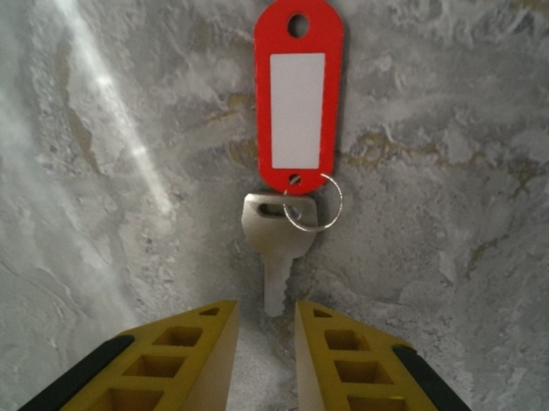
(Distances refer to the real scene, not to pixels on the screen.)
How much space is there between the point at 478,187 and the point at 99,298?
143 millimetres

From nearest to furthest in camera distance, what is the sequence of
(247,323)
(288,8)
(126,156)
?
1. (288,8)
2. (126,156)
3. (247,323)

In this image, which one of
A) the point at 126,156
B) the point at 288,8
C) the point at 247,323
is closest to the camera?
the point at 288,8

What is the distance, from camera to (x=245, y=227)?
0.284 ft

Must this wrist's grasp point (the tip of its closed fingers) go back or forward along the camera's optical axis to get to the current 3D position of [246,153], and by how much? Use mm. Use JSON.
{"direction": "back", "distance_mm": 18}

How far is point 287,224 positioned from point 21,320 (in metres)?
0.128

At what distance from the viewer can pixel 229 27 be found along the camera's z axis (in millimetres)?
66

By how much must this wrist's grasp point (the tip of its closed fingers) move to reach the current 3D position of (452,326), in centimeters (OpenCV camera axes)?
(7.2, 1.1, 0.7)

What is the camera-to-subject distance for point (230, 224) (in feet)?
0.295

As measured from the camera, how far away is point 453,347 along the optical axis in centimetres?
10.9

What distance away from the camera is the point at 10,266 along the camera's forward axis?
10.3 cm

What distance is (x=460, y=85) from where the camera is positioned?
69mm

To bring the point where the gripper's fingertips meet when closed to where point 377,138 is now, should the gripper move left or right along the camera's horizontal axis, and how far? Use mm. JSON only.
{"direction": "right", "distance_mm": 32}

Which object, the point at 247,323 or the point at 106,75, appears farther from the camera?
the point at 247,323

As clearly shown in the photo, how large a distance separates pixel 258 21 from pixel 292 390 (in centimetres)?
14.8

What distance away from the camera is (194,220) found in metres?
0.090

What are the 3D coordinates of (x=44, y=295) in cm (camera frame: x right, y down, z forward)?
(-9.5, 3.7, 10.9)

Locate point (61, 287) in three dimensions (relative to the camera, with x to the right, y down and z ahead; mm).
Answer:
(-86, 33, 107)

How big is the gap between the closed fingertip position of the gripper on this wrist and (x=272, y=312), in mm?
7

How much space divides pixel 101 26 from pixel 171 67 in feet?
0.063

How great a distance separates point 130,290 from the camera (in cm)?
10.5

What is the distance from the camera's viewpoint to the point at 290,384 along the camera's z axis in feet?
0.410

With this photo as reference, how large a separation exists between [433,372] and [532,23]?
83mm

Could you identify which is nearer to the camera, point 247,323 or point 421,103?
point 421,103

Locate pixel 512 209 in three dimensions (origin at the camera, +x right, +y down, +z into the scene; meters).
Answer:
(0.074, 0.001, 0.082)

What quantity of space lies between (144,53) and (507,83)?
9.5 cm
